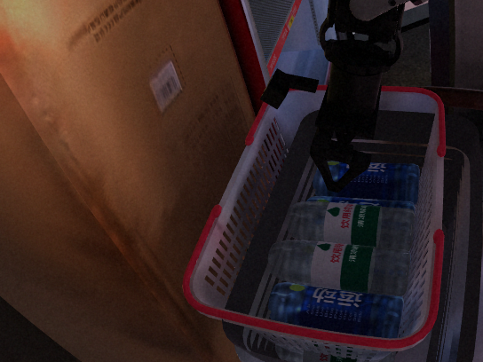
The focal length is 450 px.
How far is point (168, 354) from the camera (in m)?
0.79
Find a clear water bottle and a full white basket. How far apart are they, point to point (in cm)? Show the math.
Clear water bottle: at (370, 261), depth ≈ 52.7 cm
Full white basket: at (192, 281), depth ≈ 53.1 cm
Gap in the image plane ≈ 22.4 cm
Depth gap = 53.1 - 52.7 = 0.4 cm
Total distance = √(gap in the image plane² + depth gap²) = √(22.4² + 0.4²) = 22.4 cm
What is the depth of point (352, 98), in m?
0.46
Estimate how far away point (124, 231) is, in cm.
52.8
